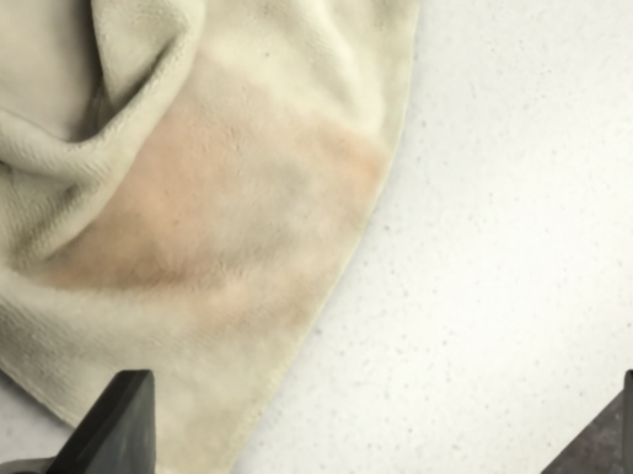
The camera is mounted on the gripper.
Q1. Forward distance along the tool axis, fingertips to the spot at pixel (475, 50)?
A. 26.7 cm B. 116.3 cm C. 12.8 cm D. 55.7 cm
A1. A.

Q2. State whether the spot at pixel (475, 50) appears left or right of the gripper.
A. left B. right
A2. B.

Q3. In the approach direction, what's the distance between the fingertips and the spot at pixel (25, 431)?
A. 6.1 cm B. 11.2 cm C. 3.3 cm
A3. B.

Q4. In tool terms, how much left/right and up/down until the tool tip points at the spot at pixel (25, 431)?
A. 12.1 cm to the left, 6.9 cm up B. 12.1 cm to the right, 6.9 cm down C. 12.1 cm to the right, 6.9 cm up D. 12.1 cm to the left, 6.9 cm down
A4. D.

